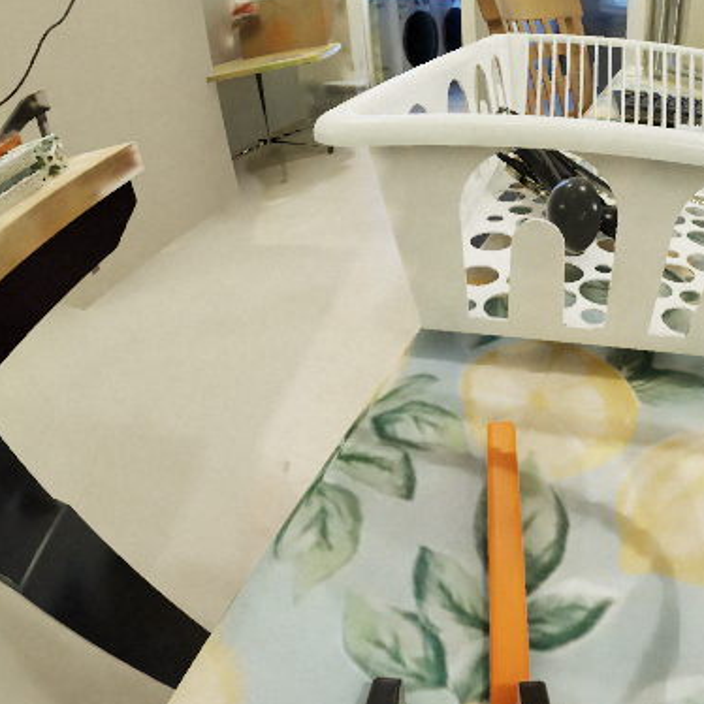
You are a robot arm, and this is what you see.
Measured from the camera, the orange strip located at (501, 477) is 6.4 in away.
Of the surface at (258, 268) and the surface at (240, 465), the one with the larger depth is the surface at (258, 268).
The surface at (305, 640) lies at roughly 5.6 in from the camera.
From the look of it, the surface at (98, 170) is 15.8 in from the camera.
In the depth comparison of the surface at (669, 115) and the surface at (151, 688), the closer one is the surface at (669, 115).
The distance between the lens and the surface at (620, 701) is 4.0 in.
The straight-line distance between the surface at (258, 268) and the orange strip located at (501, 477) is 74.6 in.
